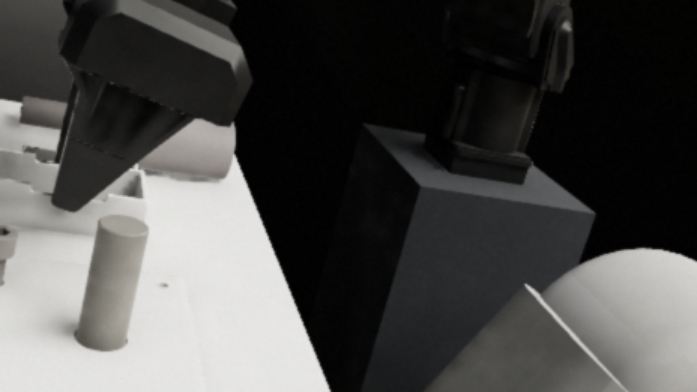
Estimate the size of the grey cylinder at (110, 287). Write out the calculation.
Actual span ≈ 4.5 cm
Endpoints: (98, 351), (125, 216)
Apparent span = √((125 - 98)² + (351 - 216)²) = 138 px
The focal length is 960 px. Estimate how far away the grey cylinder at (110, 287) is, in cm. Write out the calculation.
Distance = focal length · actual span / apparent span = 960 · 4.5 / 138 = 31.3 cm
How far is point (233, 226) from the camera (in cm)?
46.3
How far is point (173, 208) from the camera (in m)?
0.47
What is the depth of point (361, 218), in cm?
73.6
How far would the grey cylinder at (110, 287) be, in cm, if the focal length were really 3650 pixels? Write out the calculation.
Distance = focal length · actual span / apparent span = 3650 · 4.5 / 138 = 119.0 cm
